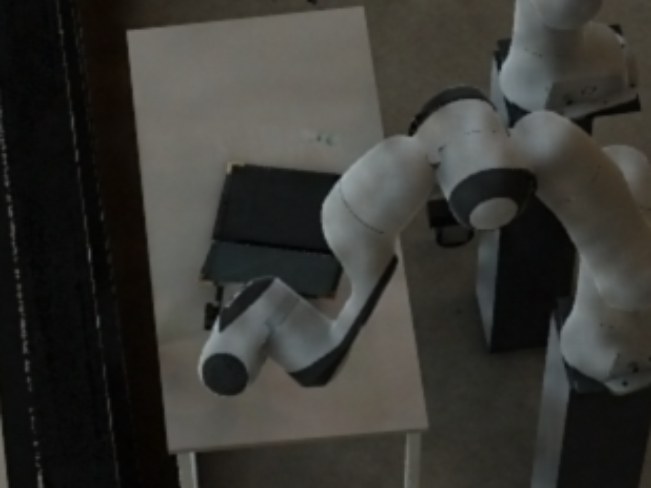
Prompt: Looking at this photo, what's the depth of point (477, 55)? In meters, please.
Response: 5.55

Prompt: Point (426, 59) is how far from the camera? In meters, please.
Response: 5.55

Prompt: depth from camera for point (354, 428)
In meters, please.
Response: 4.28

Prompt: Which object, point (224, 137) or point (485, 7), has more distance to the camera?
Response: point (485, 7)

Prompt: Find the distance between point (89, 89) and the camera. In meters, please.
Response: 5.52

